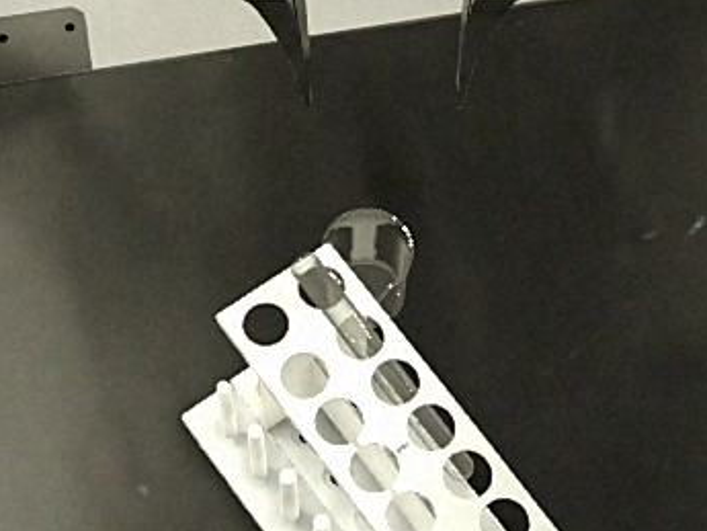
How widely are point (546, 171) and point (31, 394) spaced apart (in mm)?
314

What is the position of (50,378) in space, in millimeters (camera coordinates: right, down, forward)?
(-164, 61, 835)

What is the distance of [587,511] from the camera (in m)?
0.807

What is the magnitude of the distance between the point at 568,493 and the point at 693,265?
15.2cm

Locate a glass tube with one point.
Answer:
(367, 345)

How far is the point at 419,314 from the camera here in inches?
33.55

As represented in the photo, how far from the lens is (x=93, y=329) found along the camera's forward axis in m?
0.847

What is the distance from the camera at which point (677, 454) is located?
820mm

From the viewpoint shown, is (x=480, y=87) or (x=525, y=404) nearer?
(x=525, y=404)

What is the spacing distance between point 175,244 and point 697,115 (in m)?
0.312

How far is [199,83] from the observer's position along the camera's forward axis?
912mm

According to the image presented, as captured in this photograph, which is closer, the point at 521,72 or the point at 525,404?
the point at 525,404

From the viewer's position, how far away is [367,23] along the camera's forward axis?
1.852 metres

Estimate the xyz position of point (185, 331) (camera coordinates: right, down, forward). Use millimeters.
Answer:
(-92, 36, 847)

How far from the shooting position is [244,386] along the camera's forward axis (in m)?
0.822

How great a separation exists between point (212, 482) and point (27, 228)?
0.602 ft

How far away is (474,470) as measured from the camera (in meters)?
0.815
